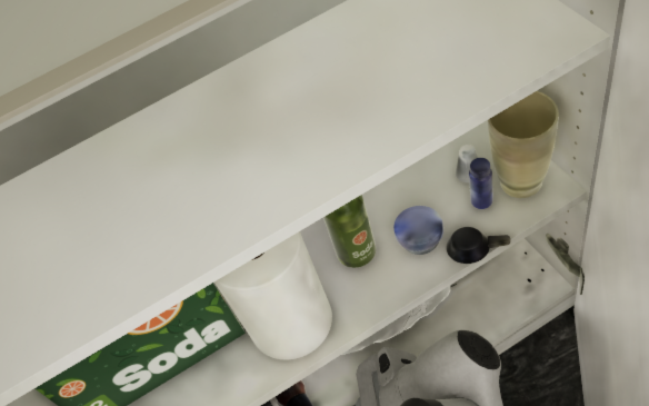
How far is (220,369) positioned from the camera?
3.134 feet

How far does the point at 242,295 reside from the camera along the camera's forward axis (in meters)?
0.803

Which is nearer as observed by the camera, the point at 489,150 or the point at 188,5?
the point at 188,5

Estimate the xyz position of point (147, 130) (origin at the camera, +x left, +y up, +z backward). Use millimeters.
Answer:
(211, 86, -840)

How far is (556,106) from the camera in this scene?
921mm

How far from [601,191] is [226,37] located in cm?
52.4

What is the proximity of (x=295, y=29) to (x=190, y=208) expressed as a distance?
29.0 centimetres

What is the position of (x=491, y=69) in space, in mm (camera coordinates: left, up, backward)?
(-188, 150, -785)

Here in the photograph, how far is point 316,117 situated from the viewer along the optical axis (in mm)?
796

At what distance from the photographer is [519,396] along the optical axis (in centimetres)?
165.2

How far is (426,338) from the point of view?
4.010 ft

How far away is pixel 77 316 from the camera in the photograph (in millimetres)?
699

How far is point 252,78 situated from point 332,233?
0.767 feet

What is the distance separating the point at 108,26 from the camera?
498 mm

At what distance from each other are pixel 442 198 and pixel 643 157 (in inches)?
15.89

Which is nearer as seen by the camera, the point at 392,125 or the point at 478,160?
the point at 392,125

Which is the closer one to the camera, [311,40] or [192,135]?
[192,135]
